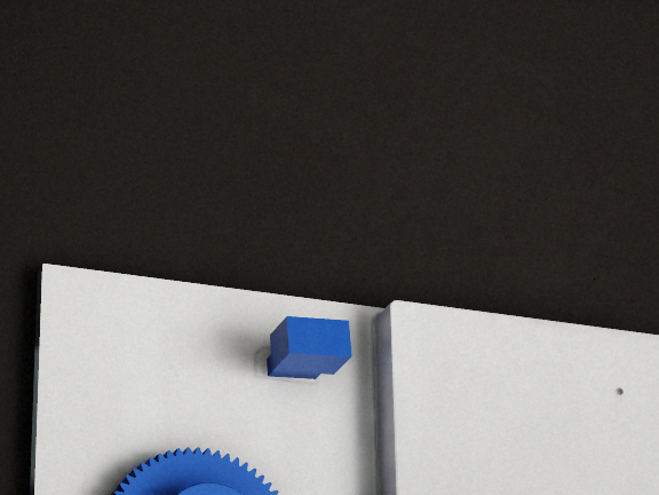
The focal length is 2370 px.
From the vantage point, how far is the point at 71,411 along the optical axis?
0.72m

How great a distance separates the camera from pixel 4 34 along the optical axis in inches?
30.58

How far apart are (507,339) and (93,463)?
5.73 inches

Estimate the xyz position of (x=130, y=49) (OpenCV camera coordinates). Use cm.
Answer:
(-6.6, -6.6, 79.2)

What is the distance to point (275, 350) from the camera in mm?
742

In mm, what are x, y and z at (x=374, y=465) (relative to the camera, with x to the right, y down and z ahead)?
(14, 69, 754)

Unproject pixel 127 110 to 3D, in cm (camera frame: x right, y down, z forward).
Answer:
(-6.7, -4.5, 78.2)

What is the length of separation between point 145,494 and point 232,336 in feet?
0.22

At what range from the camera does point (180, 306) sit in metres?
0.75

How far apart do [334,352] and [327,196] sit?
79mm

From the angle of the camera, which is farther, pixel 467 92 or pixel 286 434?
pixel 467 92

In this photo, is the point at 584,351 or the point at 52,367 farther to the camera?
the point at 584,351

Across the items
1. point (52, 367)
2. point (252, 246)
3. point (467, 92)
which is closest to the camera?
point (52, 367)

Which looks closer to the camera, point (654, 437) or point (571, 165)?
point (654, 437)

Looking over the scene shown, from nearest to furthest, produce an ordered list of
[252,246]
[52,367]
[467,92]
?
[52,367]
[252,246]
[467,92]

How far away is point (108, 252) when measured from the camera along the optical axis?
0.76m

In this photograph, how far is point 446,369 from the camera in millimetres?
762

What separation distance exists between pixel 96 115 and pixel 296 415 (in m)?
0.12

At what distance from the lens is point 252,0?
0.82m

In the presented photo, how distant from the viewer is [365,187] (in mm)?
803

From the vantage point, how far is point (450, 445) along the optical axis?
75.1 centimetres

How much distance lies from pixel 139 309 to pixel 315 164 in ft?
0.30

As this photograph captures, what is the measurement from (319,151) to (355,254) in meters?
0.04
